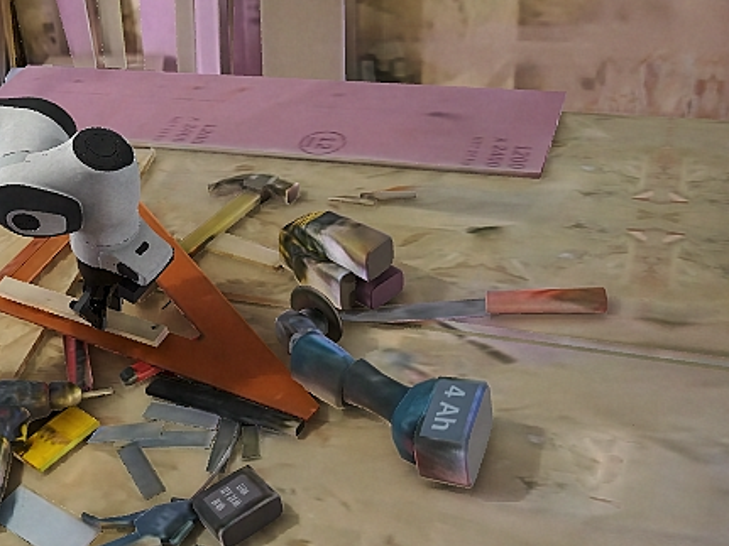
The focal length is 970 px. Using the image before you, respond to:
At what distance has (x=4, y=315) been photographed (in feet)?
4.777

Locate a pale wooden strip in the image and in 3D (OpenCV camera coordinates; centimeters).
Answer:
(29,291), at (-50.8, 2.8, 144.1)

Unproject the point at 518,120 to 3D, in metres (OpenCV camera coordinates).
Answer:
(0.274, -0.272, 1.779)

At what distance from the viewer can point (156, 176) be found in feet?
5.779

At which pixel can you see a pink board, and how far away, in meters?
[301, 115], 1.870 meters

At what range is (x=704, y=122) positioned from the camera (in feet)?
5.707

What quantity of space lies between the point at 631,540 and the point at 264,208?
0.835 meters

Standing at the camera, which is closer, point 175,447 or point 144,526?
point 144,526

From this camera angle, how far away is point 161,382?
4.310 ft

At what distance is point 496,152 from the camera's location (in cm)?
169.7

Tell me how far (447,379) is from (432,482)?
0.410 feet

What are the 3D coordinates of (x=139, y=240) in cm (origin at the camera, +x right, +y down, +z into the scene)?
(-28.5, -4.1, 121.5)

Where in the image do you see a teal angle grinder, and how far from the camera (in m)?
(433, 416), 1.130 m

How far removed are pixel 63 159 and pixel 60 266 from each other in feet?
1.594

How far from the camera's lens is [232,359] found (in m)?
1.324

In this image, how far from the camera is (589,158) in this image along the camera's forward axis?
1.680 meters

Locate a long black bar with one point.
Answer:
(183,396)

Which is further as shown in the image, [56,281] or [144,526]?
[56,281]

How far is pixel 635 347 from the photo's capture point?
4.268ft

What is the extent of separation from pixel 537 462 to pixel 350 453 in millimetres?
225

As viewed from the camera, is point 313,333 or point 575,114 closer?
point 313,333
